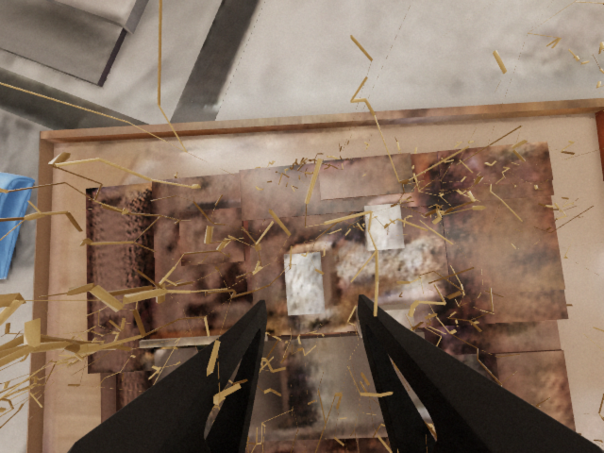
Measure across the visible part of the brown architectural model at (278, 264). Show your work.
True size ≈ 43.4 cm
Endpoints: (86, 264), (561, 264)
Apparent size = 561 − 86 = 475 px
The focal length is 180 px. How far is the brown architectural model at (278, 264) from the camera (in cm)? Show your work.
Depth = focal length × true size / apparent size = 180 × 43.4 / 475 = 16.4 cm
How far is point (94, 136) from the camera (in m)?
0.211
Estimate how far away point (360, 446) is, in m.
0.169
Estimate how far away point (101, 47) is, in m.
0.233
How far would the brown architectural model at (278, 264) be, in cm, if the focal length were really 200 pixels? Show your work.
Depth = focal length × true size / apparent size = 200 × 43.4 / 475 = 18.3 cm
